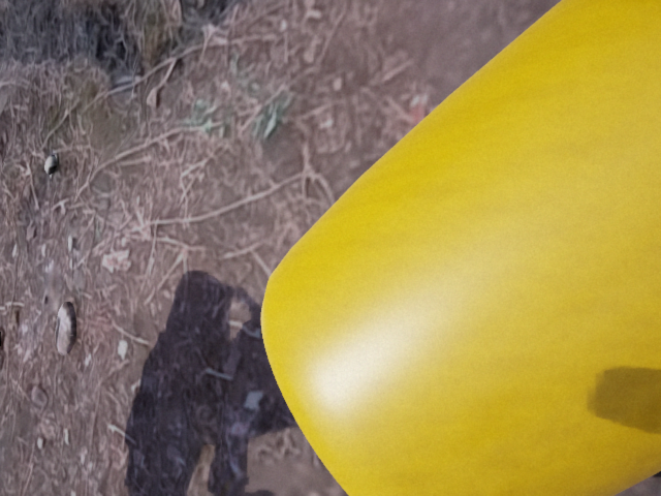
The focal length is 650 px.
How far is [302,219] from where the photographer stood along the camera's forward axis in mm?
424

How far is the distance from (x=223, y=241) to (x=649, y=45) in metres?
0.34

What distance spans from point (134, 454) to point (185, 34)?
1.109 ft

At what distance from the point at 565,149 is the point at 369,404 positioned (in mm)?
82

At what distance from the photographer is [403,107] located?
1.233ft

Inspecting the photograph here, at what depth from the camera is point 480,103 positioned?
0.18 meters

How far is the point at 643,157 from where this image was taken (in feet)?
0.49

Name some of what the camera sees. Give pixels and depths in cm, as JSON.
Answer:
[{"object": "loose stone", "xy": [66, 317], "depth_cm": 59.7}]

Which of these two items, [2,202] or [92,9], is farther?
[2,202]

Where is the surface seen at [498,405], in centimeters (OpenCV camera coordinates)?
(4.2, 3.9, 16.3)

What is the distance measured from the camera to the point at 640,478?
18.4 cm

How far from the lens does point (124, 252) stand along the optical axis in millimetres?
545

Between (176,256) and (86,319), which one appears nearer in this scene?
(176,256)

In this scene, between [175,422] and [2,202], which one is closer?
[175,422]

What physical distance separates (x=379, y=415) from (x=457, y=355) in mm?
27

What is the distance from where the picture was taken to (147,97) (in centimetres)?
54.6

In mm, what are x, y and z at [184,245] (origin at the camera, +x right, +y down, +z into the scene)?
(-110, -2, 488)

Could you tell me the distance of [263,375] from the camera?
43.2cm
